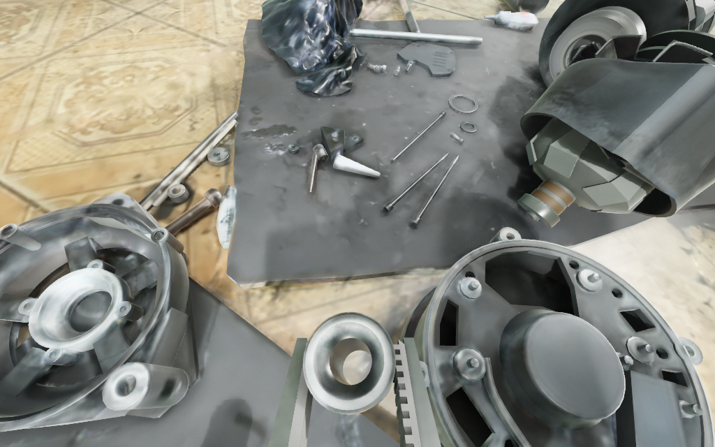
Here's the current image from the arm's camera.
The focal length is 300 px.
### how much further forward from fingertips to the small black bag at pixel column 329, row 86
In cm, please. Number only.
32.3

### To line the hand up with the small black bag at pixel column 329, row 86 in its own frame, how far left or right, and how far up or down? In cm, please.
3.3 to the left, 6.3 up

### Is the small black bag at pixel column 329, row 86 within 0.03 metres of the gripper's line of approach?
No

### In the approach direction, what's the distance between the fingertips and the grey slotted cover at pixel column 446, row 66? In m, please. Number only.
0.385

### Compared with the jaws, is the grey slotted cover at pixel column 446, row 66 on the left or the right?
right

